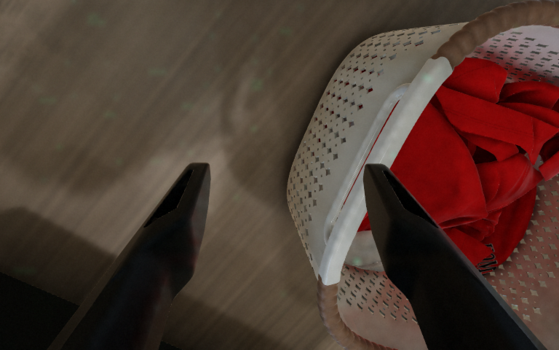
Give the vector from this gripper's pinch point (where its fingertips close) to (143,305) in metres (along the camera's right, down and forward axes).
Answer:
(-0.024, 0.022, -0.038)

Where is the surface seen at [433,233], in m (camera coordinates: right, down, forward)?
(0.029, 0.011, 0.069)

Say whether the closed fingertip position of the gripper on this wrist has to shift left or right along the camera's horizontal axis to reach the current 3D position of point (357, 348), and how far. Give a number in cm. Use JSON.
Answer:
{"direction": "right", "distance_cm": 4.7}

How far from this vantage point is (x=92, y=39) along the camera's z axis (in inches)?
10.05

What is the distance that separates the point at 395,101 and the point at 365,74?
0.179ft

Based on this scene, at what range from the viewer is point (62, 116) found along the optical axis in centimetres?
26.9

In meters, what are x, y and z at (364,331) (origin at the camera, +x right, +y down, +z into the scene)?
(0.058, 0.107, 0.250)

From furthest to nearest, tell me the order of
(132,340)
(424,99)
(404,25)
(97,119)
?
(404,25)
(97,119)
(424,99)
(132,340)

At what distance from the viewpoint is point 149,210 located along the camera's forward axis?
0.313 metres

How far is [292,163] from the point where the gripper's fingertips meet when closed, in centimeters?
23.4

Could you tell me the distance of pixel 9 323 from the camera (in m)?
0.236

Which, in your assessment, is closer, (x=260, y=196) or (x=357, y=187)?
(x=357, y=187)

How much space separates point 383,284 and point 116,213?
9.59 inches

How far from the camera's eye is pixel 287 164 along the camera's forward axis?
0.329 metres

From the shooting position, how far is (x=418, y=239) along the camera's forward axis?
0.070m

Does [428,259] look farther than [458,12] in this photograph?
No

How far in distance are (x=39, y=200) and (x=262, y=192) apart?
18.0 cm

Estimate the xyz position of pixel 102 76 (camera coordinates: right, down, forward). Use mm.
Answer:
(-129, -72, 265)

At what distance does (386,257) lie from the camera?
7.9cm

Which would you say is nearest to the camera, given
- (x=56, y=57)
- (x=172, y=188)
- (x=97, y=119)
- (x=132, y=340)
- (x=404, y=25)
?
(x=132, y=340)

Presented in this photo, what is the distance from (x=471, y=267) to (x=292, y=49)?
0.848ft

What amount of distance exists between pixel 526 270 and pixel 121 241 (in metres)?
0.388

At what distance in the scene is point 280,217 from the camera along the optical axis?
0.349 m

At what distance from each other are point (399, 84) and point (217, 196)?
0.187 metres

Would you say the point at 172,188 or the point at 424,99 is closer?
the point at 172,188

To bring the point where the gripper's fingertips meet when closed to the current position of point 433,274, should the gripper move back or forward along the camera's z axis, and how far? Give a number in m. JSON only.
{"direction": "back", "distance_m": 0.032}

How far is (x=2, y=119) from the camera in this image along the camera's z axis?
26.0 centimetres
